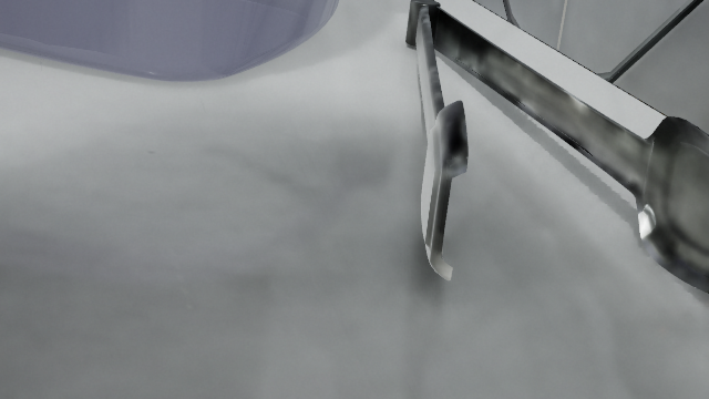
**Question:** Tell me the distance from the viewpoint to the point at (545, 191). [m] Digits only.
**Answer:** 0.424

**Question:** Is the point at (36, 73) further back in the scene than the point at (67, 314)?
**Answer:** yes

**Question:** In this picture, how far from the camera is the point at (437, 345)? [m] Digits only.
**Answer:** 0.323

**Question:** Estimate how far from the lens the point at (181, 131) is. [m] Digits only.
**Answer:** 0.435

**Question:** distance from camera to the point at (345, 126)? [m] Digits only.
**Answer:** 0.457

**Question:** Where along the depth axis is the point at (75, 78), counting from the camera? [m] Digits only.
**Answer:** 0.472

